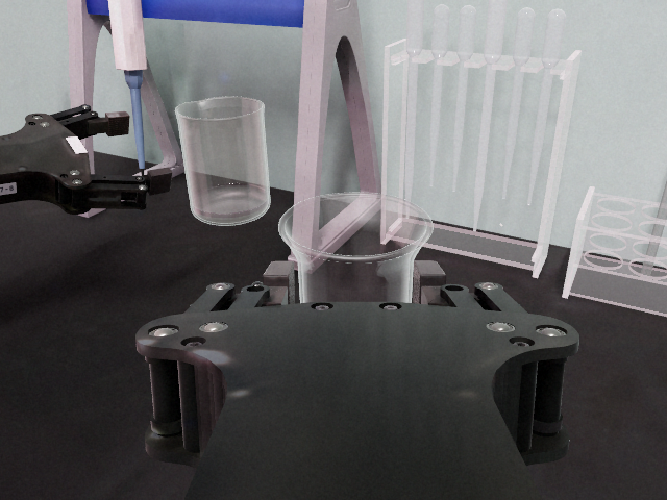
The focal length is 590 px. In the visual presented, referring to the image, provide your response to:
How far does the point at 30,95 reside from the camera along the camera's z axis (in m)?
0.89

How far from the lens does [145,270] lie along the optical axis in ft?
1.81

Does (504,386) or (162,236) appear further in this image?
(162,236)

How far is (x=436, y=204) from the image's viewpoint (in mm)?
631

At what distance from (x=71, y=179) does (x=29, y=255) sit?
0.731 ft

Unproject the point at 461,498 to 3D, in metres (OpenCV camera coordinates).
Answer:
(0.015, 0.029, 0.069)

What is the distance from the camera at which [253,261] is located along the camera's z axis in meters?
0.56

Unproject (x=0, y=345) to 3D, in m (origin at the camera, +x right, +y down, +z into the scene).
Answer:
(-0.254, 0.073, 0.456)

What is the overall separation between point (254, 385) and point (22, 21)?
0.90 m

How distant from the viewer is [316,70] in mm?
488

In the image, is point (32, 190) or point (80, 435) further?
point (32, 190)

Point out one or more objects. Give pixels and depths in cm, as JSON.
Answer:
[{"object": "long translucent tube", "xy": [416, 9], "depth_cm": 48.8}, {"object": "tall clear rack", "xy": [500, 249], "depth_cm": 55.0}, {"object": "clear glass beaker", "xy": [227, 125], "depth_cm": 57.5}, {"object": "erlenmeyer flask", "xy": [340, 241], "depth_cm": 19.5}]

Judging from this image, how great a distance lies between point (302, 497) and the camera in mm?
69

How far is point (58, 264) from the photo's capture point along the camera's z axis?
567 mm

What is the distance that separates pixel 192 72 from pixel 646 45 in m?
0.49

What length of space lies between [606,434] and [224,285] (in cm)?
29.9

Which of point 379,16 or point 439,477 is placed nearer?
point 439,477

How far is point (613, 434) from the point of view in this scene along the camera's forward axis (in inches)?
14.18
